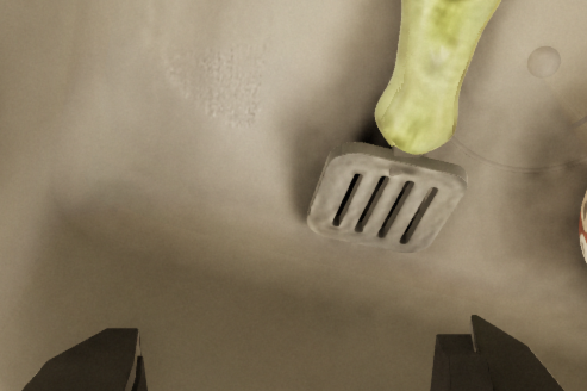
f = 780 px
What forward advance puts the fingertips level with the spot at pixel (x=574, y=227)? Report lengths in centimetres. Format: JSON
=> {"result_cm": 9.8}
How big is the sideways gap from the hand to the spatula, and which way? Report lengths in centimetres. Format: JSON Positive means left.
=> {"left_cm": -2.6}
Where does the spot at pixel (x=560, y=144) sit laterally compared with the fingertips? Report lengths in centimetres. Format: JSON Positive means left.
=> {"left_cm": -6.5}
How far are the pincers' tips from the spot at pixel (x=276, y=56)? Report lengths in centimetres. Format: JSON
=> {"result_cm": 10.2}
Tell me the distance from the camera to the spatula. Report lengths in centimetres. Format: JSON
=> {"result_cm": 17.6}
Teleop check — nudging the hand 20 cm forward, would it still be short of the spot at pixel (x=560, y=144)? Format: JSON
=> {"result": false}
is the spot at pixel (x=574, y=227) more right than the gripper fingers
Format: JSON
=> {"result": true}
